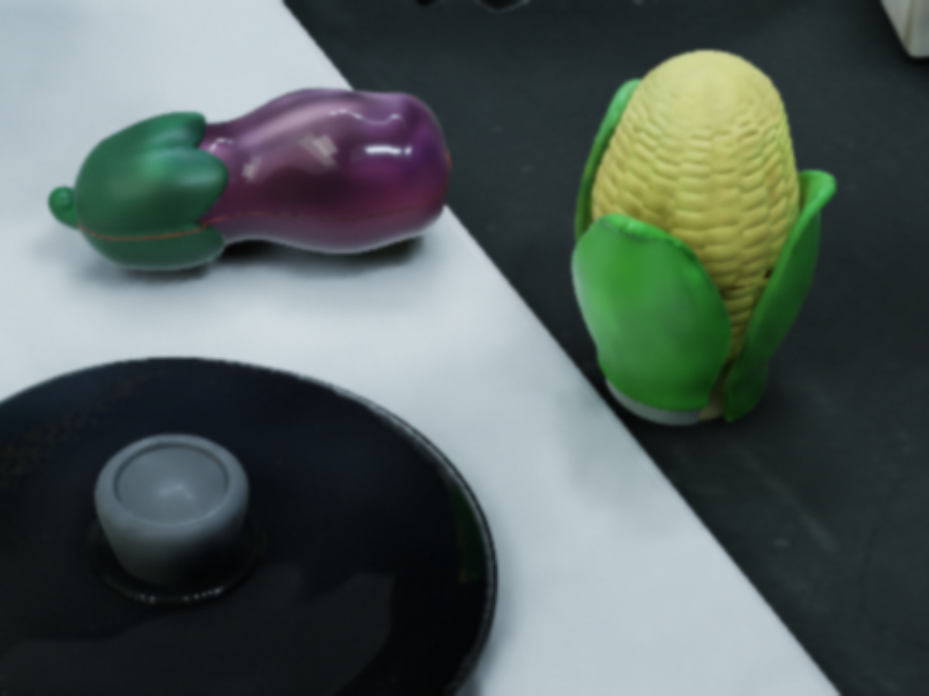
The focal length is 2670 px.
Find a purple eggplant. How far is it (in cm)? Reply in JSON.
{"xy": [328, 182], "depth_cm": 53.7}
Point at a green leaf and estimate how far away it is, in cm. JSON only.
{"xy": [624, 290], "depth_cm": 49.6}
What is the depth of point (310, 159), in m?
0.537
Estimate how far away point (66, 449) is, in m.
0.500
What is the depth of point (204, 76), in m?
0.611
